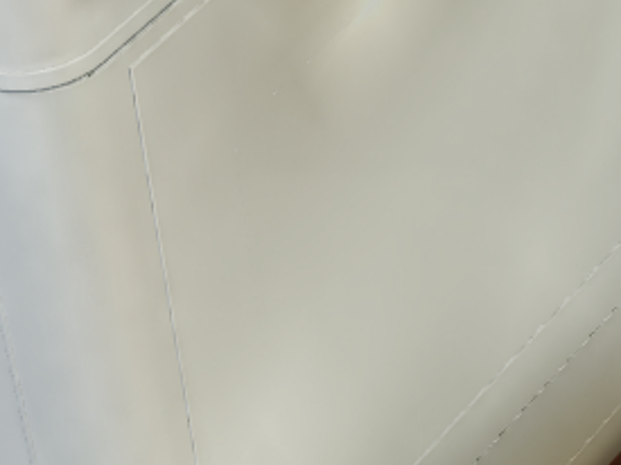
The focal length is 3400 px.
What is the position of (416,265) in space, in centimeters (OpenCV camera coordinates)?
(2.4, 0.7, 76.9)

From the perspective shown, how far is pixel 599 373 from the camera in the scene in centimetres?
87.3

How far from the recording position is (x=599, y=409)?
88.1 cm

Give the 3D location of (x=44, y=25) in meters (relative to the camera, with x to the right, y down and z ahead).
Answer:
(-0.049, -0.038, 0.625)

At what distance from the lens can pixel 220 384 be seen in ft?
2.35

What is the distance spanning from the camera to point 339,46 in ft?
2.32

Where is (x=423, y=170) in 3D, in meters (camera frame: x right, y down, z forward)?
(0.025, -0.014, 0.755)

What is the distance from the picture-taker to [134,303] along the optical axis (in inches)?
26.69

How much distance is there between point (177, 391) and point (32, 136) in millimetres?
83

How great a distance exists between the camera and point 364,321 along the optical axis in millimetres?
759

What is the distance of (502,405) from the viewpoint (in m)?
0.83

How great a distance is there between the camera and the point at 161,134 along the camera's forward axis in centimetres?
66.1

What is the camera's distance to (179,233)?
2.231ft
